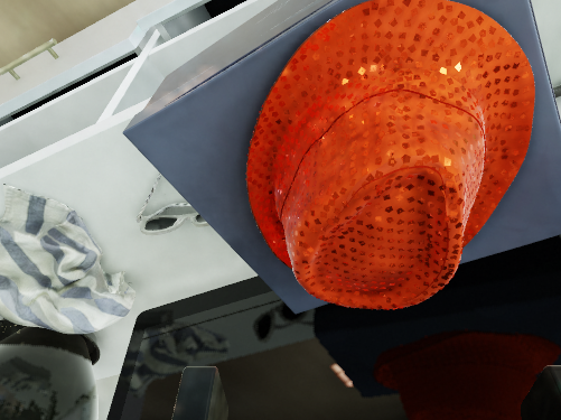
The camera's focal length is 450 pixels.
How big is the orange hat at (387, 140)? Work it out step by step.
True size: about 21.9 cm
Opposite edges: (299, 283), (471, 6)
Size in the image = sqrt((471 - 299)^2 + (283 - 6)^2) = 326 px
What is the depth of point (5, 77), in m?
0.913
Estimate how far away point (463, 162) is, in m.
0.266
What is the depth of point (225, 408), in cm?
10.7
